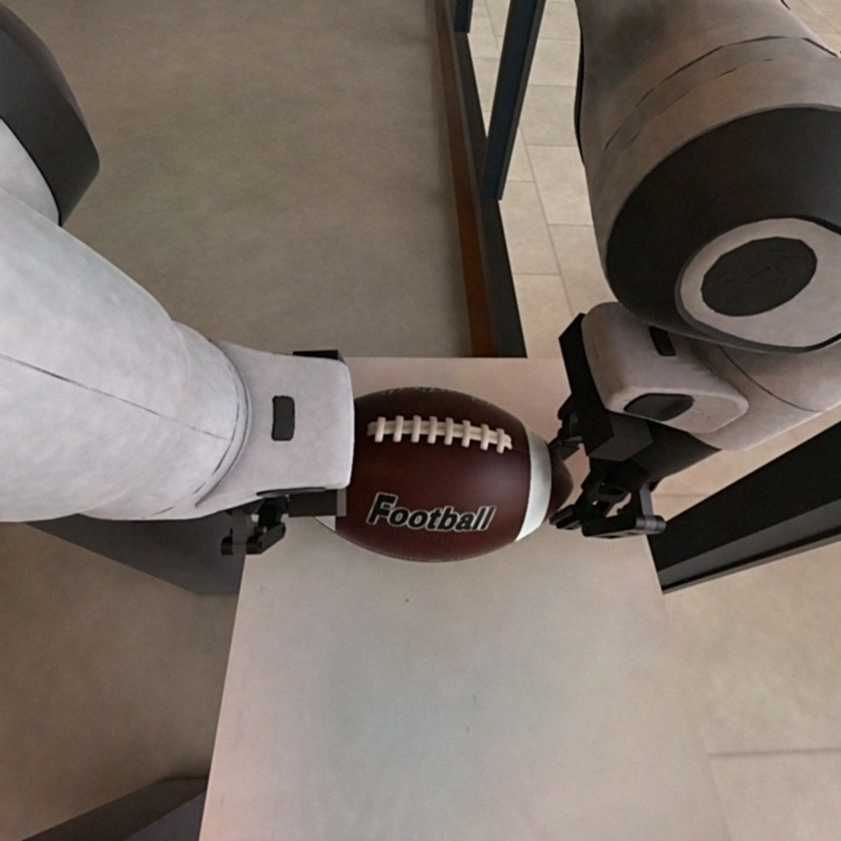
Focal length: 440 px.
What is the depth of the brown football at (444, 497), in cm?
34.4
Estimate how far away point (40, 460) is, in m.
0.108
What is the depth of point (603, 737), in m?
0.374
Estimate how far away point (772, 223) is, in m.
0.139
